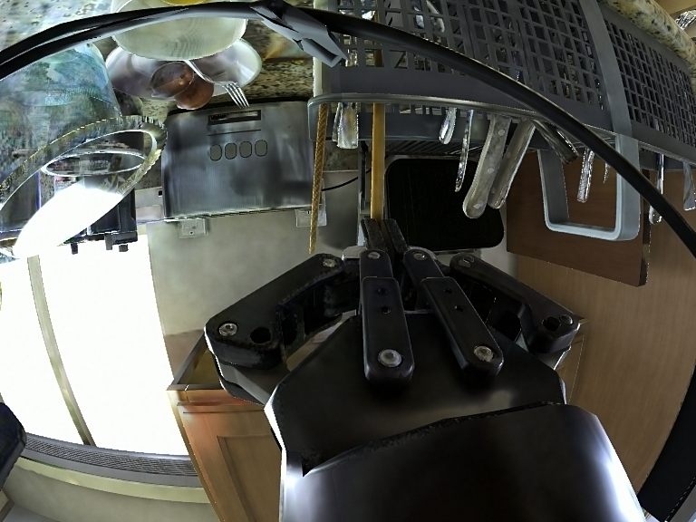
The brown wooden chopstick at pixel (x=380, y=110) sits 16.0cm from the camera.
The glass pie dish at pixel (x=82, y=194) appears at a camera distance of 25.5cm.
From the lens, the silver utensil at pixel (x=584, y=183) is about 28.2cm away.
